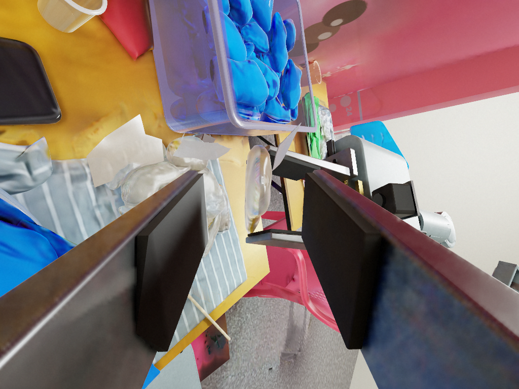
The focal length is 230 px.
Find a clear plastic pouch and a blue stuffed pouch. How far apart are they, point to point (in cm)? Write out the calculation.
Clear plastic pouch: pixel (253, 195), depth ≈ 9.9 cm
Blue stuffed pouch: pixel (277, 28), depth ≈ 41.8 cm
Gap across the image ≈ 29.9 cm
Depth gap = 41.8 − 9.9 = 31.9 cm
Straight-line distance = √(gap across the image² + depth gap²) = √(29.9² + 31.9²) = 43.7 cm
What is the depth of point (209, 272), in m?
0.402
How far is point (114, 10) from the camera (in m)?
0.292
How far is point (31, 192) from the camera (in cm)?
22.4
